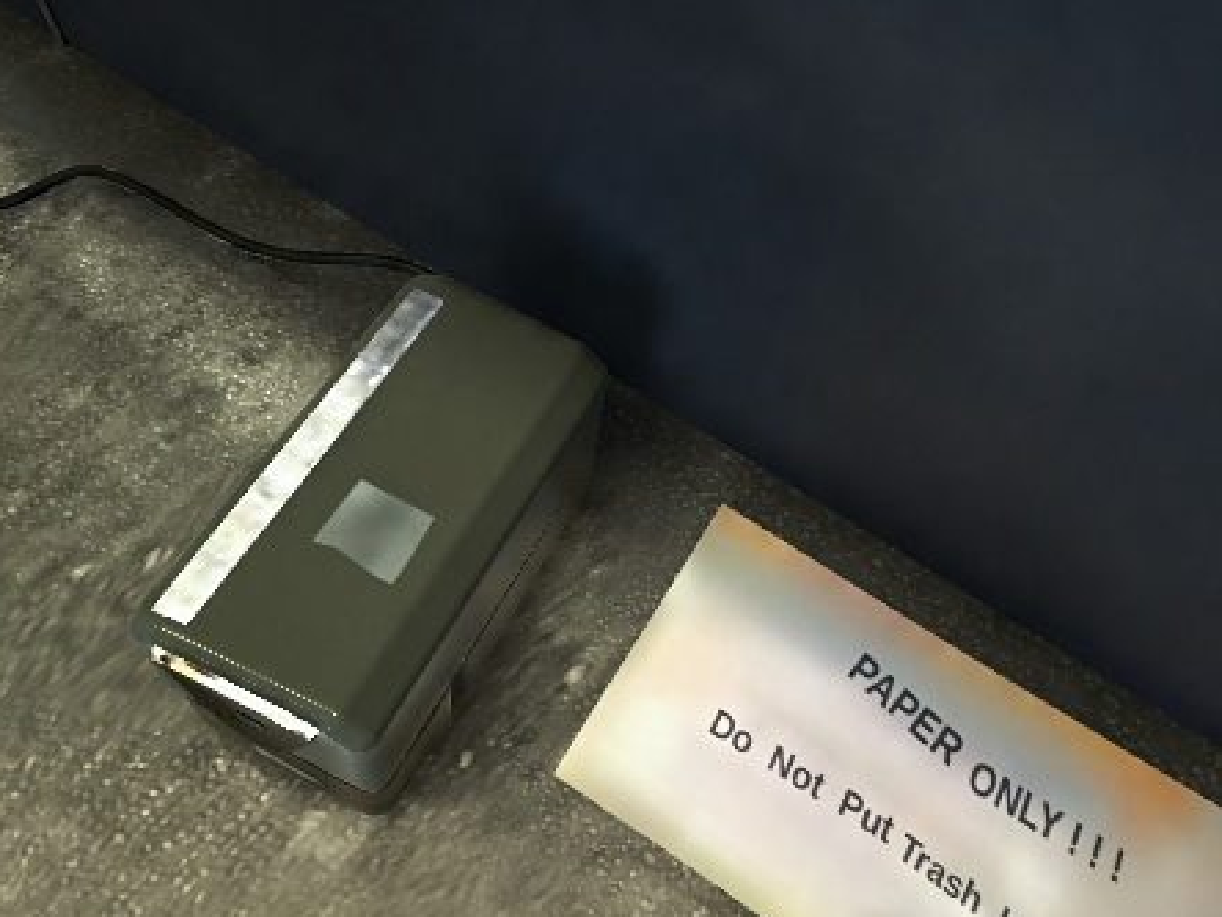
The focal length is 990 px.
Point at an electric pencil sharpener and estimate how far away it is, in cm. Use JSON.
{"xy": [350, 634], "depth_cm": 27.4}
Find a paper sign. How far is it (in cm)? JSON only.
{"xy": [1063, 841], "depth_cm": 36.4}
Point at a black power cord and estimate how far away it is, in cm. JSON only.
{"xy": [23, 194], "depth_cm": 43.5}
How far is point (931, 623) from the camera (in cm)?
40.4
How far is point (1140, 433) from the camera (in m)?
0.297
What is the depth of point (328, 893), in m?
0.329
